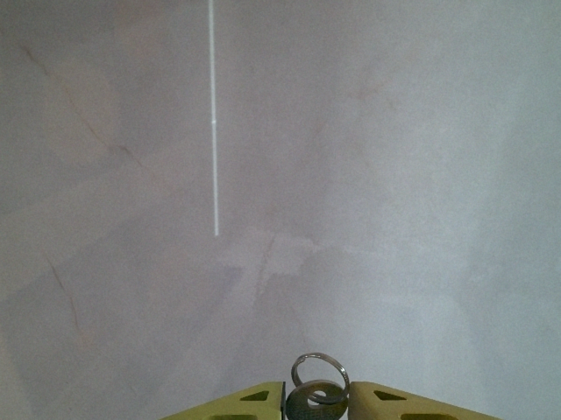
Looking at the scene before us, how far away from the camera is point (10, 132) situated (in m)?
0.201

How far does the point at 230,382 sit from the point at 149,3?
210mm

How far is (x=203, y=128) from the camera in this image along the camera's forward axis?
0.163 m

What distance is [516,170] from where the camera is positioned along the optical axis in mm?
131

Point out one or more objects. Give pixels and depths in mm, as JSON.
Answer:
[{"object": "small key", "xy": [334, 398], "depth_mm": 93}]

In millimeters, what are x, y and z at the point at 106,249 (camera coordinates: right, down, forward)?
(-103, 24, 215)

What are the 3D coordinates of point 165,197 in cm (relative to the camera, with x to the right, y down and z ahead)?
(-5.9, -0.6, 18.6)

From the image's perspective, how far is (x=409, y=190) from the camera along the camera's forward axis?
145 millimetres

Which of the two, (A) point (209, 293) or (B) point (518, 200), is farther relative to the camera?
(A) point (209, 293)

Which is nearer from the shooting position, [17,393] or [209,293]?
[209,293]

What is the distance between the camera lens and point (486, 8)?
0.115m

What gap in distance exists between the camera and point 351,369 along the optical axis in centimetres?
19.2

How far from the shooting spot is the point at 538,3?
11.1 cm

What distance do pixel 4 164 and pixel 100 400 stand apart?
19.3 cm

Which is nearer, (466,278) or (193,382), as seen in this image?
(466,278)

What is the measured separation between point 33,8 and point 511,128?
0.206 m

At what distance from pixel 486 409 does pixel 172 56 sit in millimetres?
218

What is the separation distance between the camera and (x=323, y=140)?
14.8 centimetres
